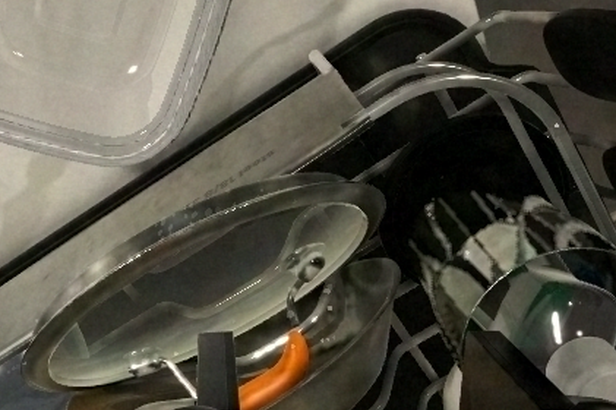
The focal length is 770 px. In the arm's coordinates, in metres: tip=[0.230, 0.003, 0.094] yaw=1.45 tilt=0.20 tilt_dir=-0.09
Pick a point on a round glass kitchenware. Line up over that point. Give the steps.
Round glass kitchenware: pixel (310, 232)
Spot straight below the gripper: (291, 214)
Offset right in the picture ≈ 0.009 m
Offset up in the picture ≈ -0.013 m
Picture right, in the arm's axes = (cos(yaw), sin(yaw)) = (cos(1.45), sin(1.45)) = (0.121, 0.993)
Picture up, in the arm's axes = (-sin(yaw), cos(yaw)) = (-0.993, 0.121)
Move = offset right × picture right + offset up × picture up = 0.009 × (0.121, 0.993) + (-0.013) × (-0.993, 0.121) = (0.014, 0.007) m
Target = tip + move = (0.230, 0.003) + (0.014, 0.007) = (0.244, 0.010) m
Length of the move = √(0.014² + 0.007²) = 0.016 m
Lined up already (within 0.02 m)? 0.016 < 0.02, so yes
